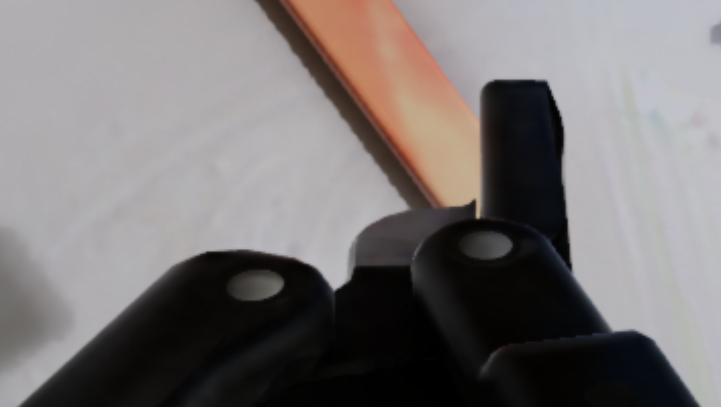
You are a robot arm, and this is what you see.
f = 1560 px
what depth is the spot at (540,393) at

The distance from the camera to the spot at (540,393) comes out to 9.7 cm.

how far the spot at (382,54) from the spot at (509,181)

The estimated distance from the spot at (509,181) to the spot at (382,54) is 15.8 cm.

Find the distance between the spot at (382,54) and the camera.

The distance from the camera to the spot at (382,54) is 29.7 cm.

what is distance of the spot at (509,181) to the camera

The distance from the camera to the spot at (509,181) comes out to 14.1 cm.

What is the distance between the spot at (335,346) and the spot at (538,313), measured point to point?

The distance from the spot at (335,346) to the spot at (538,313) is 1.7 cm.

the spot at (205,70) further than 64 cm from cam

No

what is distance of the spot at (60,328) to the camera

The camera sees the spot at (60,328) at a depth of 29.0 cm.

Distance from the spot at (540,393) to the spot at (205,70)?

The spot at (540,393) lies at a distance from the spot at (205,70) of about 21.3 cm.

